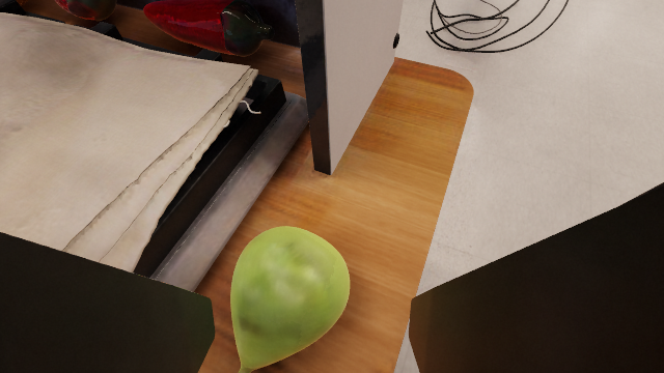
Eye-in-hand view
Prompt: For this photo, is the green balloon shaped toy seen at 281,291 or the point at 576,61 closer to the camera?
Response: the green balloon shaped toy seen at 281,291

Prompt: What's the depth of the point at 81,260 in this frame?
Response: 3.9 centimetres

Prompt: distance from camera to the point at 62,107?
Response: 11.9 centimetres

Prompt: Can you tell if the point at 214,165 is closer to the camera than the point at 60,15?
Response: yes

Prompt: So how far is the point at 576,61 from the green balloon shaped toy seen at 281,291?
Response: 134.7 centimetres

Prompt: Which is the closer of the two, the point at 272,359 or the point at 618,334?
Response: the point at 618,334

